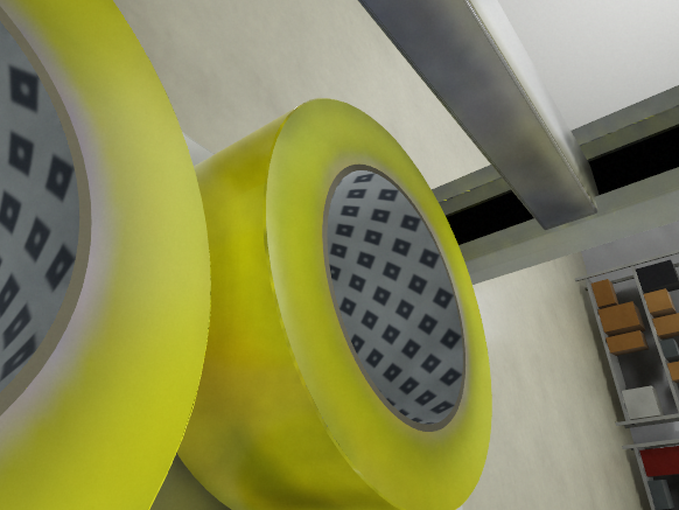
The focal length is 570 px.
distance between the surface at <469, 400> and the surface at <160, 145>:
12.8 cm.
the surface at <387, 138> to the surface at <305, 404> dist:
10.9 cm.
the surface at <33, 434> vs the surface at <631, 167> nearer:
The surface at <33, 434>.
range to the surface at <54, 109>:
8.7 cm.
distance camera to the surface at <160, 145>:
10.3 cm.
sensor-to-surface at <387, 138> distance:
19.6 cm.
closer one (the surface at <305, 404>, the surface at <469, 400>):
The surface at <305, 404>.
